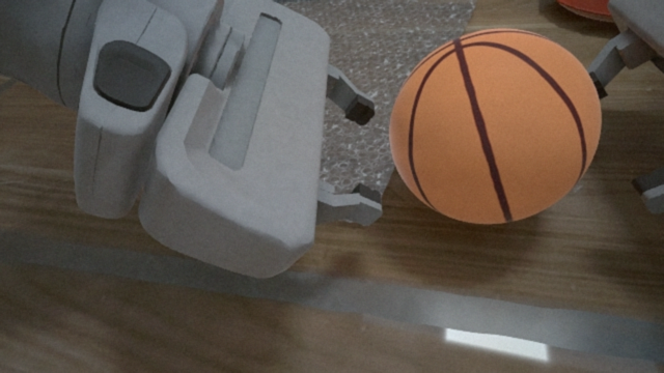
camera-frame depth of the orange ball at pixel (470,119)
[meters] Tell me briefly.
Roughly 0.166 m.
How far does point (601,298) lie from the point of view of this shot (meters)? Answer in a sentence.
The camera is 0.196 m from point (601,298).
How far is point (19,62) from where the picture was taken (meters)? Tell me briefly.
Depth: 0.147 m.
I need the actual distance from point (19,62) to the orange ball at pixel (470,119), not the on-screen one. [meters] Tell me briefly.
Around 0.202 m, point to point.
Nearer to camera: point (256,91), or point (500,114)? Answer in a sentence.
Point (500,114) is in front.
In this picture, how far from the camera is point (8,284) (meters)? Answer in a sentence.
Its depth is about 0.267 m.
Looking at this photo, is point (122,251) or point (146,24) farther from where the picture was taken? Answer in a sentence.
It's point (122,251).
